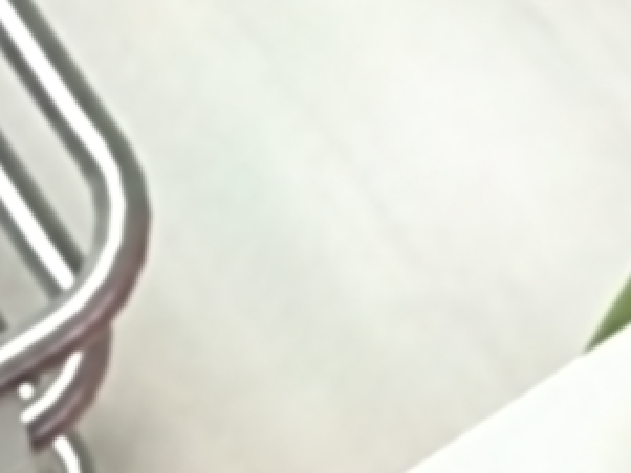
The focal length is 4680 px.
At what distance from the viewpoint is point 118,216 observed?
690mm

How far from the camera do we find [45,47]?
2.309 ft

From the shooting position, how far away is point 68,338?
683 mm

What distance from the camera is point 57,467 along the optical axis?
30.94 inches

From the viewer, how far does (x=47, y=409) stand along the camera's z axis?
72.1 centimetres

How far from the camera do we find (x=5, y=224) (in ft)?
2.423

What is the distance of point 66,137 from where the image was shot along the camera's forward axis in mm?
699

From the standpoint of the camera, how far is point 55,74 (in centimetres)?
70.1

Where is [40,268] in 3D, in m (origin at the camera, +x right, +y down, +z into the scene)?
(-0.043, 0.005, 0.733)

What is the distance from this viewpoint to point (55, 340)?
26.87 inches
